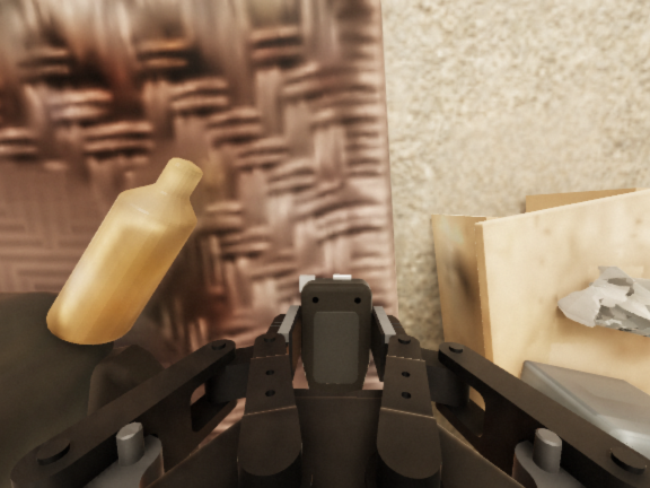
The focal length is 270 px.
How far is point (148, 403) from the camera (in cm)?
7.2
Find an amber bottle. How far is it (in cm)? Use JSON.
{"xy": [116, 259], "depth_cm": 11.6}
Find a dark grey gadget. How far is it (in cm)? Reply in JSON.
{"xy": [339, 356], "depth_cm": 14.2}
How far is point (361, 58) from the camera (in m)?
0.136
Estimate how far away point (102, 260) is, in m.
0.116
